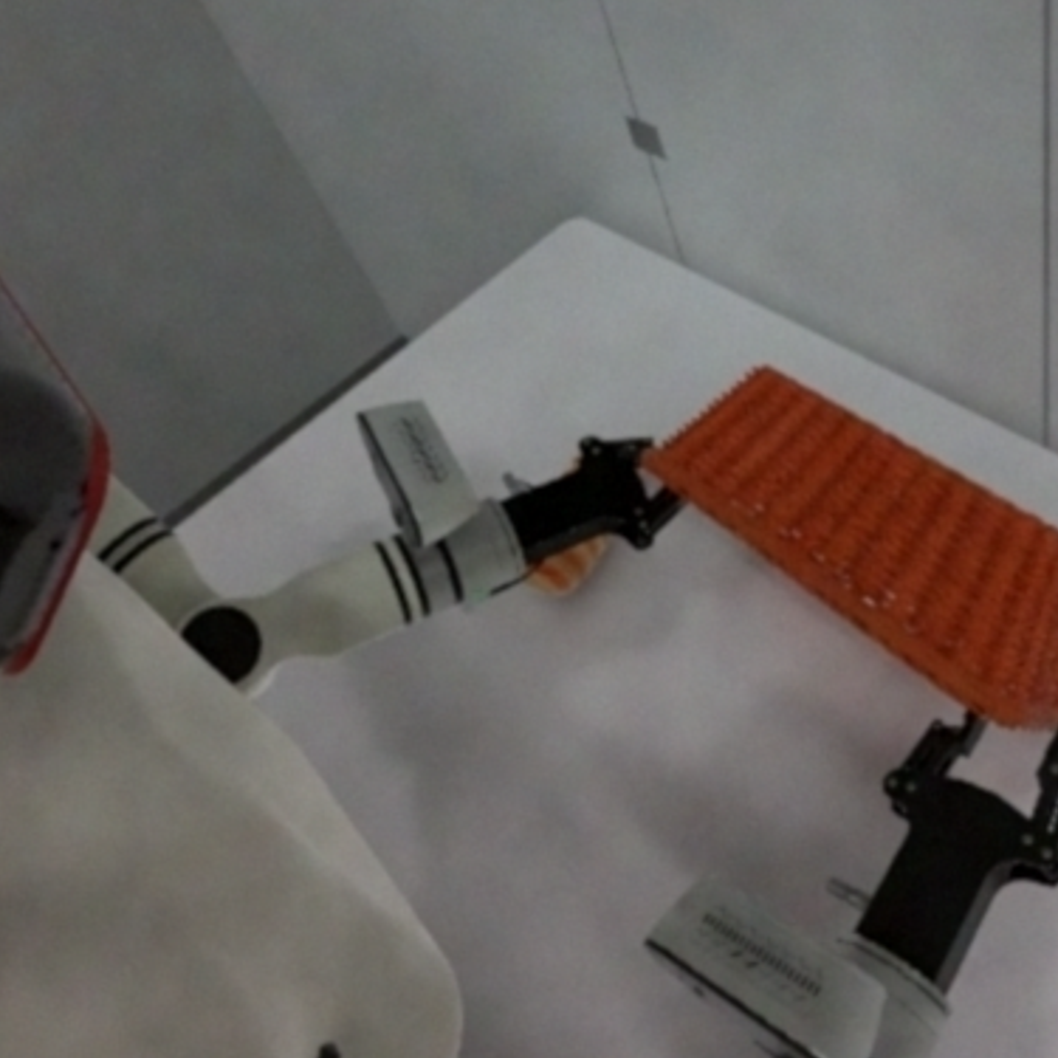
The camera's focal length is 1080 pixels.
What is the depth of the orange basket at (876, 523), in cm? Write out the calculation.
Real size ≈ 10.3 cm
Edges: (852, 626), (944, 465)
Size in the image = √((944 - 852)² + (626 - 465)²) = 185 px
Distance = focal length × real size / size in the image = 1080 × 10.3 / 185 = 60.1 cm
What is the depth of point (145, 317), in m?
2.012
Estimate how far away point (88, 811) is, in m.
0.268
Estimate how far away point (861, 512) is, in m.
0.608
